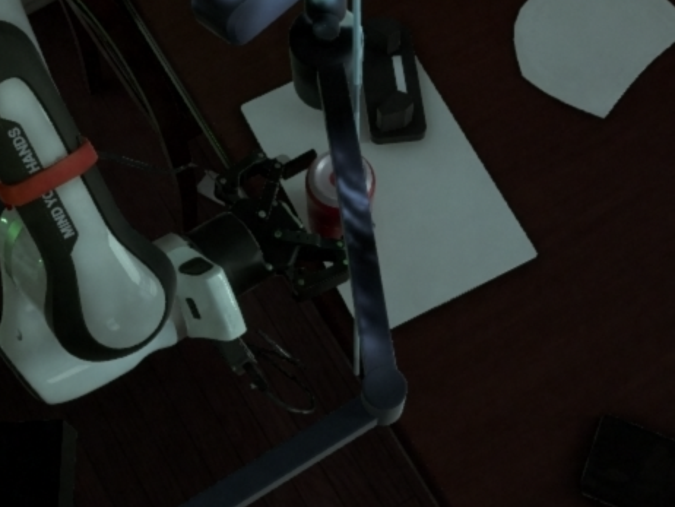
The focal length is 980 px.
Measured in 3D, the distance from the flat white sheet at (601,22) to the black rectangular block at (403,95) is 25.9 cm.
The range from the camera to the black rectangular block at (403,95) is 102.7 cm.
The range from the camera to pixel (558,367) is 98.3 cm.
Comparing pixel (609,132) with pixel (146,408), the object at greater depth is pixel (146,408).
